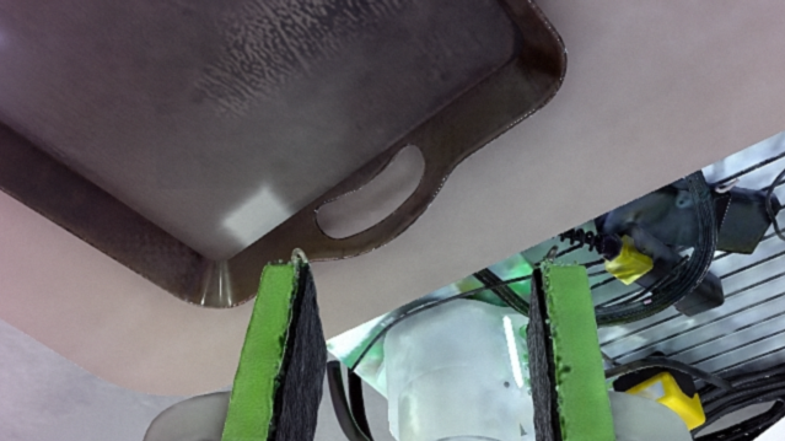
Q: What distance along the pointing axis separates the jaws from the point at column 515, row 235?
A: Around 272 millimeters.
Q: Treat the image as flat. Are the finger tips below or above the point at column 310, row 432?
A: Above.
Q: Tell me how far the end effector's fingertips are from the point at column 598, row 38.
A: Around 300 millimeters.
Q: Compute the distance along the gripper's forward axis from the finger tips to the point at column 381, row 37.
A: Around 263 millimeters.
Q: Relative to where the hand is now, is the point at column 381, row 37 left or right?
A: Left.
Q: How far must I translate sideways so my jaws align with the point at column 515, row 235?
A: 43 millimeters right.
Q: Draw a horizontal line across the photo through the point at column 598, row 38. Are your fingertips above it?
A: No.
